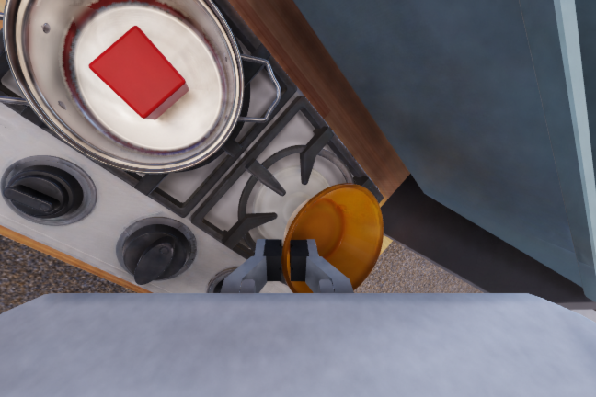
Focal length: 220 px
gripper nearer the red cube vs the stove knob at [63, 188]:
The red cube.
